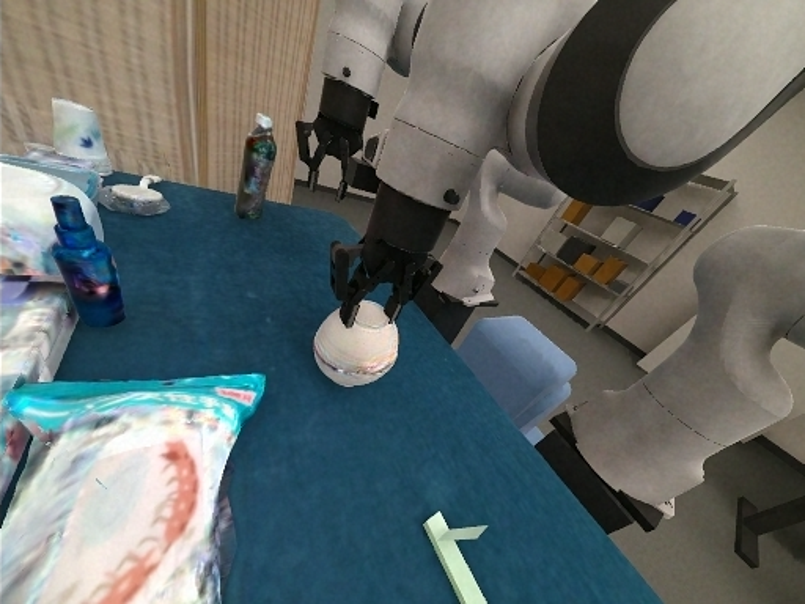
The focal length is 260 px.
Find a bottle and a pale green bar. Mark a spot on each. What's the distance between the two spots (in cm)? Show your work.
Bottle: pixel (257, 159), depth ≈ 58.7 cm
Pale green bar: pixel (448, 551), depth ≈ 25.5 cm
Gap in the image plane ≈ 67.2 cm
Depth gap = 58.7 − 25.5 = 33.2 cm
Straight-line distance = √(gap in the image plane² + depth gap²) = √(67.2² + 33.2²) = 75.0 cm
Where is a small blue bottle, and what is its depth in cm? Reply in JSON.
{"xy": [96, 307], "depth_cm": 29.2}
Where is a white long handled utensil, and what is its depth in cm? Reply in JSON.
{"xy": [132, 203], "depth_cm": 48.5}
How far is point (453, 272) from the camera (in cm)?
69.6
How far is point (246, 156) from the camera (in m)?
0.589
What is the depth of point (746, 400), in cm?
30.4
